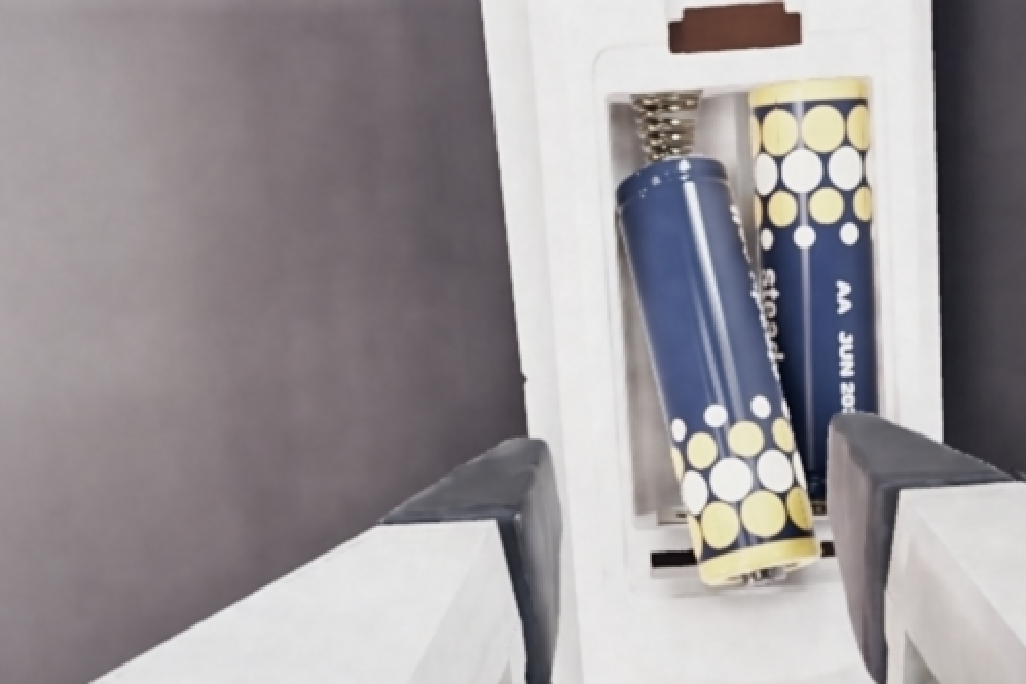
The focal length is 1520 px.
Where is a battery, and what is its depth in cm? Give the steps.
Location: (741, 508)
Opposite edges: (662, 160), (766, 583)
Size in pixels = √((766 - 662)² + (583 - 160)²) = 436 px
Real size ≈ 5.1 cm
Depth = focal length × real size / size in pixels = 1520 × 5.1 / 436 = 17.8 cm
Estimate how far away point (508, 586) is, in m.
0.144
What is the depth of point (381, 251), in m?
0.199
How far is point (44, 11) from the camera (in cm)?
19.5
